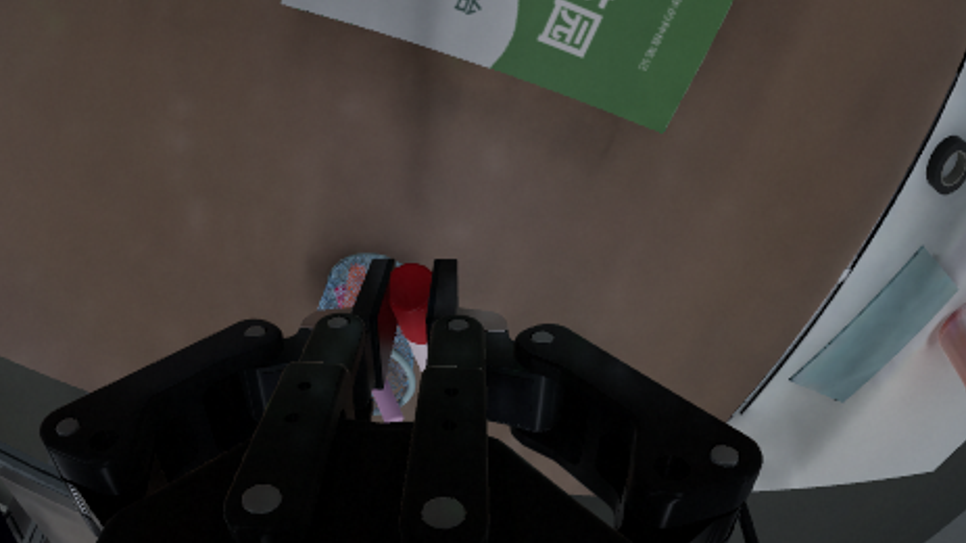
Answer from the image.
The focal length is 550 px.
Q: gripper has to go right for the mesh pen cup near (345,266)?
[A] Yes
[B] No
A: B
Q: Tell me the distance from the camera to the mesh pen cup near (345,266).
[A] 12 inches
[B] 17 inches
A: B
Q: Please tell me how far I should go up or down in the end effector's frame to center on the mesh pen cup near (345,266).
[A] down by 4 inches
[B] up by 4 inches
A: A
